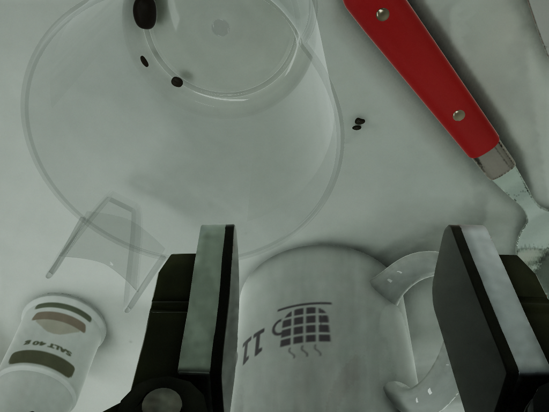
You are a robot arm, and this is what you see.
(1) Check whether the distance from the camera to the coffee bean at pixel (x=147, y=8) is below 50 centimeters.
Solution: Yes
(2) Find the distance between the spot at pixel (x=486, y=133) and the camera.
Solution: 24 centimeters
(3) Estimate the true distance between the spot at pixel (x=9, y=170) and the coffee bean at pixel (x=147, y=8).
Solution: 10 centimeters
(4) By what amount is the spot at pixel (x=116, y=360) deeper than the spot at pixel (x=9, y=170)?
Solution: 7 centimeters
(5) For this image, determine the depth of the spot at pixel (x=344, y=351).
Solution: 24 centimeters
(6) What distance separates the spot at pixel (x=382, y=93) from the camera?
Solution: 24 centimeters
